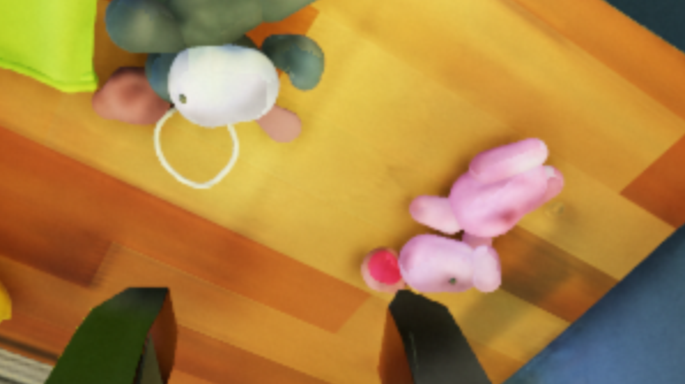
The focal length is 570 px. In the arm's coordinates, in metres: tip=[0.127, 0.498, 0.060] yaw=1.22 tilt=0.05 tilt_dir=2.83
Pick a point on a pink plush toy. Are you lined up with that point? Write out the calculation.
Pink plush toy: pixel (493, 203)
Going straight down, the gripper lands at: (281, 152)
Error right in the image ~ 0.071 m
Error up in the image ~ -0.007 m
Image right, in the arm's axes = (cos(yaw), sin(yaw)) = (cos(1.22), sin(1.22)) = (0.344, 0.939)
Image up, in the arm's axes = (-sin(yaw), cos(yaw)) = (-0.939, 0.344)
Move = error right * image right + error up * image up = 0.071 * (0.344, 0.939) + (-0.007) * (-0.939, 0.344) = (0.031, 0.064) m
Goal = tip + move = (0.127, 0.498) + (0.031, 0.064) = (0.158, 0.562) m
Distance to move = sqrt(0.031**2 + 0.064**2) = 0.071 m
Lined up (within 0.02 m)? 0.071 >= 0.02, so no
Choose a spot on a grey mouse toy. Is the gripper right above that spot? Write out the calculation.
Grey mouse toy: pixel (196, 54)
Going straight down, the gripper lands at: (281, 152)
Error right in the image ~ -0.022 m
Error up in the image ~ 0.046 m
Image right, in the arm's axes = (cos(yaw), sin(yaw)) = (cos(1.22), sin(1.22)) = (0.344, 0.939)
Image up, in the arm's axes = (-sin(yaw), cos(yaw)) = (-0.939, 0.344)
Move = error right * image right + error up * image up = -0.022 * (0.344, 0.939) + 0.046 * (-0.939, 0.344) = (-0.051, -0.005) m
Goal = tip + move = (0.127, 0.498) + (-0.051, -0.005) = (0.076, 0.493) m
Distance to move = sqrt((-0.051)**2 + (-0.005)**2) = 0.051 m
Lined up (within 0.02 m)? 0.051 >= 0.02, so no
